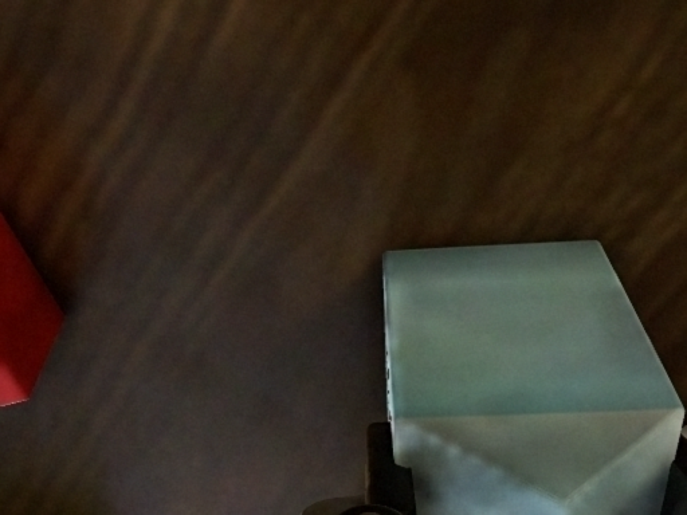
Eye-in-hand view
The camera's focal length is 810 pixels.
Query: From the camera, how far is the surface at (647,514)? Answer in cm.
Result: 14.0 cm
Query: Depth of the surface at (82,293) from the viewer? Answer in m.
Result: 0.184 m
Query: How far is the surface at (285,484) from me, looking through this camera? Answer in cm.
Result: 22.0 cm
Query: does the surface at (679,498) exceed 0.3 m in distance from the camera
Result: No
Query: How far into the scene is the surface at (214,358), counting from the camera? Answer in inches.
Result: 7.7 in
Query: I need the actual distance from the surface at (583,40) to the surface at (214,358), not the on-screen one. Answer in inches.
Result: 4.3 in
